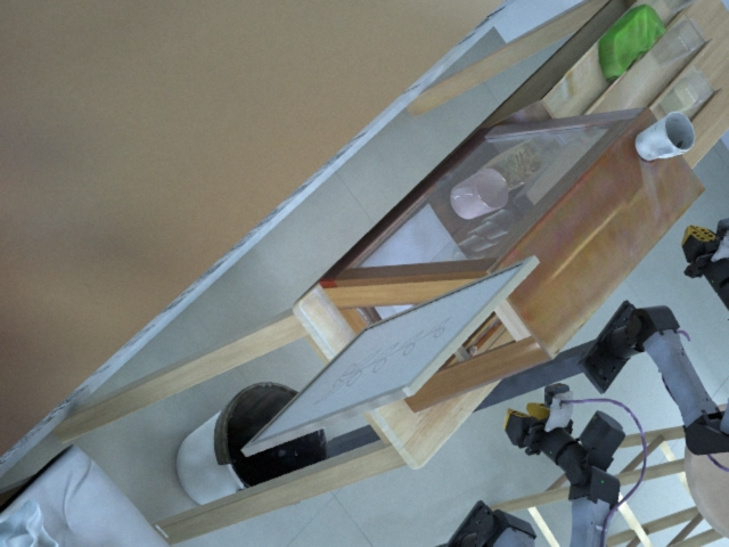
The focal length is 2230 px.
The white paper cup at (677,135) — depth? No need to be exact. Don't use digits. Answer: Four hundred fifteen centimetres
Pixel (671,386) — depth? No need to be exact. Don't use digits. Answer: Four hundred thirty-nine centimetres
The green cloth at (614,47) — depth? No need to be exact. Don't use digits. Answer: Four hundred forty-eight centimetres
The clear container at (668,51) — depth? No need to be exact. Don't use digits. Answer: Four hundred sixty-five centimetres
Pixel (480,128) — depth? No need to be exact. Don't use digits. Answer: Four hundred fifty centimetres
